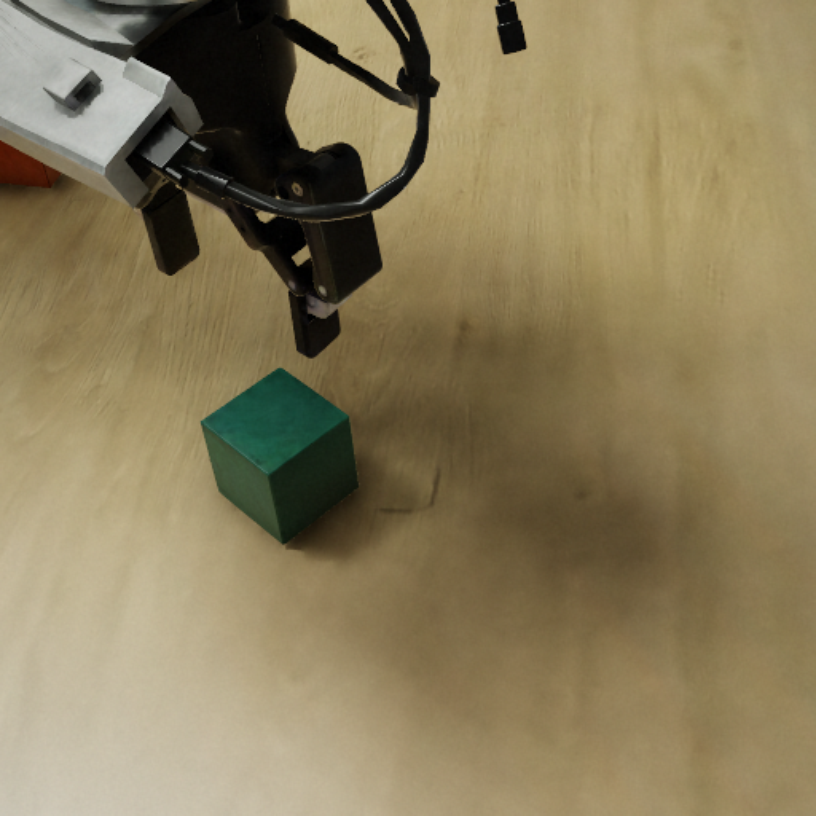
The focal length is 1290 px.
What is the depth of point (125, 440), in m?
0.66
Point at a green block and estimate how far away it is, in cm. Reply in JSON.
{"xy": [286, 443], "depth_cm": 58.5}
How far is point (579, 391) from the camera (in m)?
0.67
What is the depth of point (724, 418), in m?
0.65
